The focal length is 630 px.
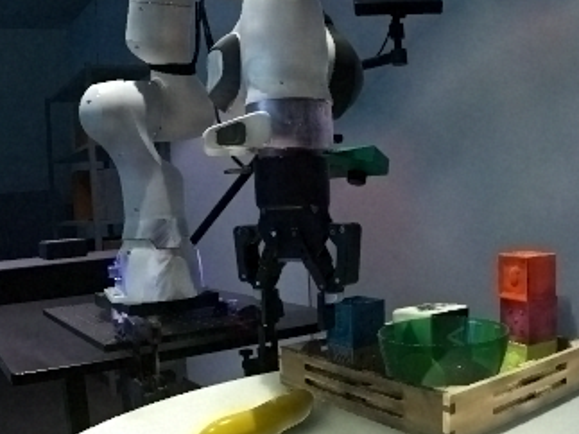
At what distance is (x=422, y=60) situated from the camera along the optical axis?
1830 millimetres

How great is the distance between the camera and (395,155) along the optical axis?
6.431ft

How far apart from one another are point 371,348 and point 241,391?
0.583 feet

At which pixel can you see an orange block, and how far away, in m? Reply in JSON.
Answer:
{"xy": [517, 269], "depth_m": 0.729}

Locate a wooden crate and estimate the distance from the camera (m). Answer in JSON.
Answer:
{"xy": [504, 397], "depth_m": 0.608}

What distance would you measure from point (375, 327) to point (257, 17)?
0.41 meters

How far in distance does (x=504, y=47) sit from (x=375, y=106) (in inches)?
21.21

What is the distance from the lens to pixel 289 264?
98.24 inches

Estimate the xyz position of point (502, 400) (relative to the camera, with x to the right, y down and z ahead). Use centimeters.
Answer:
(22.3, 18.5, 60.7)

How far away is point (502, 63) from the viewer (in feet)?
5.21

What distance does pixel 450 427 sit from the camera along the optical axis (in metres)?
0.56

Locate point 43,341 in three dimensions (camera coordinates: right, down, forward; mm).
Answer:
(-411, 205, 985)

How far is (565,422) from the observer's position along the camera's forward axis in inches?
23.45

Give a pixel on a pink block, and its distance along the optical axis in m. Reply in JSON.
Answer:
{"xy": [538, 325], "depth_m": 0.721}

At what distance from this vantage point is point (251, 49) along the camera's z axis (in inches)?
23.52

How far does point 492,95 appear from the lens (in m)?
1.63
